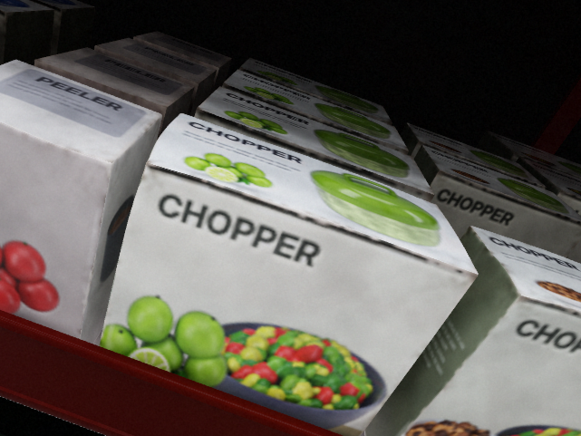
Q: distance camera the chopper box at <236, 286>
Round it.
A: ~19 centimetres
Q: How far off is the surface at <14, 232> from whoever took this picture? Round it.
A: ~18 centimetres
Q: Verify: the surface at <235, 306> has smaller depth from the camera than the surface at <378, 424>.
A: Yes
